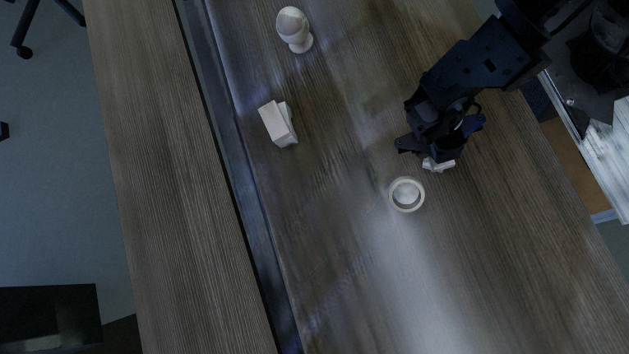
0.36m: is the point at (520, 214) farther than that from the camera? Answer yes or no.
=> yes
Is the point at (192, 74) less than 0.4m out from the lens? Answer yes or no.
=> no
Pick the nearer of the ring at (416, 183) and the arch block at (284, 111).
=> the ring
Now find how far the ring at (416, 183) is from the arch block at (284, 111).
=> approx. 0.240m
